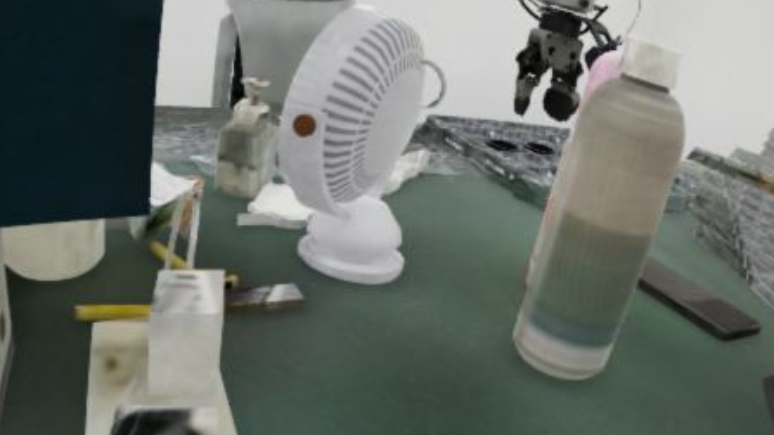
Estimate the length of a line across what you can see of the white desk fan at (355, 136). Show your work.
Real span ≈ 20.1 cm
Opposite edges: (322, 272), (386, 12)
Span in the image = √((386 - 322)² + (272 - 12)²) = 268 px
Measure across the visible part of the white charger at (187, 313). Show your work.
Real span ≈ 6.2 cm
Opposite edges: (187, 270), (187, 395)
Span in the image = 395 - 270 = 125 px
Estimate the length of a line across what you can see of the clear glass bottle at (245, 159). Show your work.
Real span ≈ 7.0 cm
Opposite edges: (242, 197), (249, 125)
Span in the image = √((249 - 242)² + (197 - 125)²) = 72 px
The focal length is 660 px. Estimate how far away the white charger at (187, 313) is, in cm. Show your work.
Distance from the camera = focal length · real span / span in the image = 660 · 6.2 / 125 = 32.7 cm
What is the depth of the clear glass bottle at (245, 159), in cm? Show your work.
Distance from the camera = focal length · real span / span in the image = 660 · 7.0 / 72 = 64.2 cm
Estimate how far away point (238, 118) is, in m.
0.594
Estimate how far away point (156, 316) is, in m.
0.287
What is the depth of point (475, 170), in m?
0.844
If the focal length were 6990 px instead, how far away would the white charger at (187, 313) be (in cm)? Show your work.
Distance from the camera = focal length · real span / span in the image = 6990 · 6.2 / 125 = 346.7 cm
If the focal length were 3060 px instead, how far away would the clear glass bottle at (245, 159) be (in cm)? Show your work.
Distance from the camera = focal length · real span / span in the image = 3060 · 7.0 / 72 = 297.5 cm
